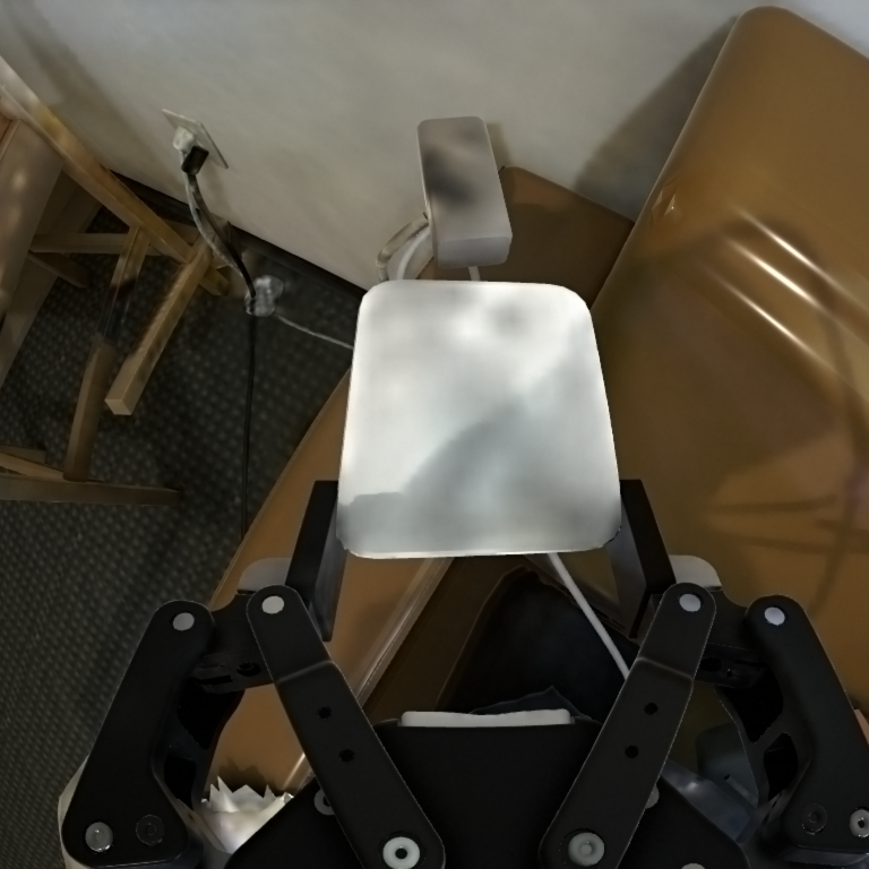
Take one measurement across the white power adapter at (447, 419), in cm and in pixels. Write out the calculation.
Physical size ≈ 6.8 cm
Opposite edges: (345, 419), (609, 419)
Size in pixels = 609 - 345 = 264 px
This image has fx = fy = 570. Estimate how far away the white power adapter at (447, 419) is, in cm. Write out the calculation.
Depth = focal length × physical size / size in pixels = 570 × 6.8 / 264 = 14.7 cm
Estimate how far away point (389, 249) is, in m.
0.309
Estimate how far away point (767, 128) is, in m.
0.132
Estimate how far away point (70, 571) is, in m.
0.977
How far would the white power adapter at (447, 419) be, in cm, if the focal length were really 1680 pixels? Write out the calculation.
Depth = focal length × physical size / size in pixels = 1680 × 6.8 / 264 = 43.3 cm
